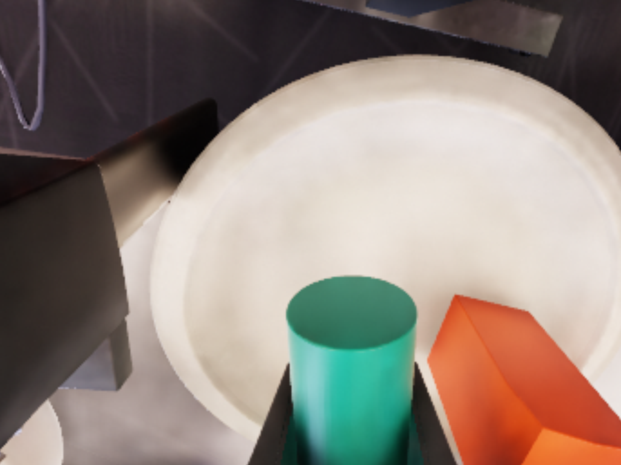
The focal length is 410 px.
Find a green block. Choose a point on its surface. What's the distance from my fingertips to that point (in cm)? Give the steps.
Where the fingertips would meet: pixel (356, 376), depth ≈ 11.1 cm
Green block: pixel (335, 384), depth ≈ 8.1 cm
Ahead = object depth - fingertip depth = 8.1 - 11.1 = -3.0 cm
Right of the fingertips ≈ -0.4 cm
Down from the fingertips ≈ -0.9 cm
Distance = √(ahead² + right² + down²) = √((-3.0)² + (-0.4)² + (-0.9)²) = 3.2 cm
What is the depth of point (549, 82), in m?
0.839
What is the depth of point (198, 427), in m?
0.169
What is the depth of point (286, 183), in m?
0.120
